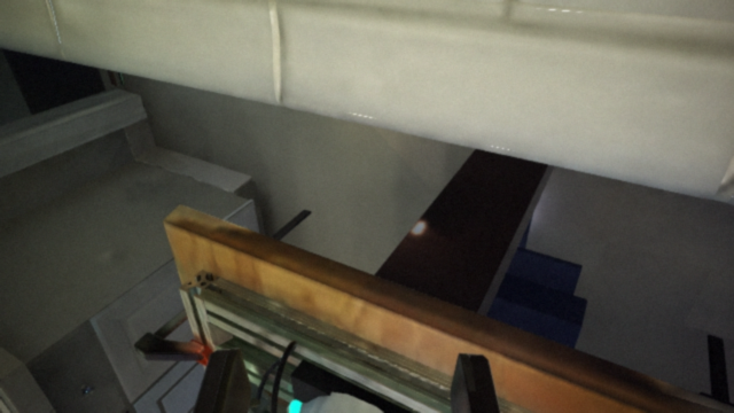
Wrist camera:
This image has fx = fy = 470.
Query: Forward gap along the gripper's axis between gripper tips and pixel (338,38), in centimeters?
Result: 10.6 centimeters
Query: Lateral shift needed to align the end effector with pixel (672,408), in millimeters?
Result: right by 221 millimeters
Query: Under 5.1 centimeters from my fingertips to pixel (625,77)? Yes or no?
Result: no
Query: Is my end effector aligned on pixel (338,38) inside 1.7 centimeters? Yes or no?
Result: no
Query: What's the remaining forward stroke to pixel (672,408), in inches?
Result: 3.8 inches
